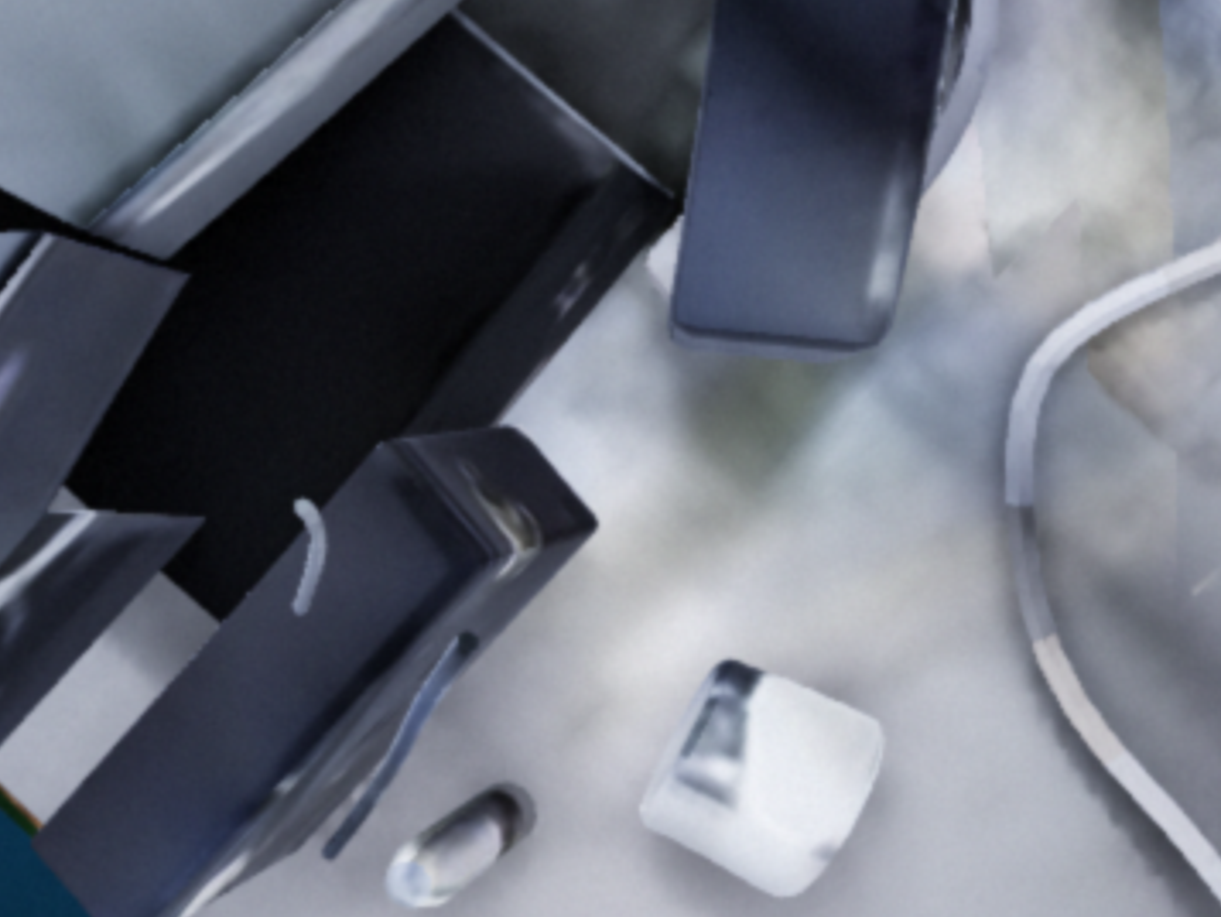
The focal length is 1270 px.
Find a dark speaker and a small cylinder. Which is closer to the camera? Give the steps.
Dark speaker: at (781, 114), depth ~ 26.9 cm
Small cylinder: at (504, 805), depth ~ 35.2 cm
Compare the depths: 26.9 < 35.2
Answer: dark speaker
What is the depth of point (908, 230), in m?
0.27
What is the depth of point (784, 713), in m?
0.32
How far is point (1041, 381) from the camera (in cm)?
32.4
